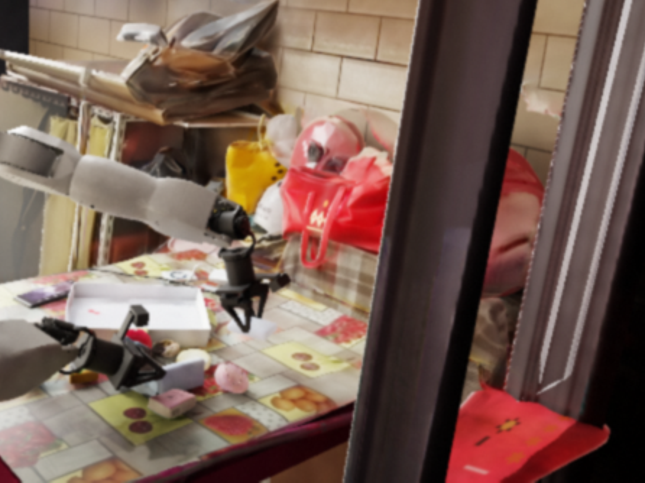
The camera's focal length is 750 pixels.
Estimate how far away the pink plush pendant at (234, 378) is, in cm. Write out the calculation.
Actual size: about 6.6 cm
Endpoints: (215, 371), (248, 384)
Size in the image = sqrt((248 - 215)^2 + (384 - 371)^2) = 35 px
Distance from the camera = focal length * actual size / size in the image = 750 * 6.6 / 35 = 141.4 cm
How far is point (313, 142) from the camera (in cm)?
223.1
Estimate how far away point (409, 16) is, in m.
2.226
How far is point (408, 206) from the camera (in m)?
1.083
